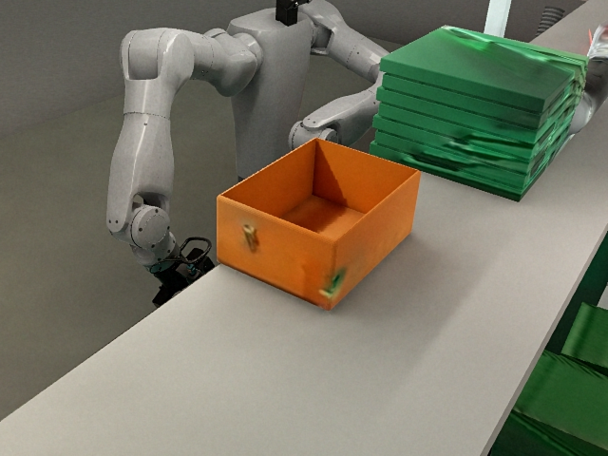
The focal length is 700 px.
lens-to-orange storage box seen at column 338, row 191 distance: 108.3 cm
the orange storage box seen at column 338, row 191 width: 25.3 cm
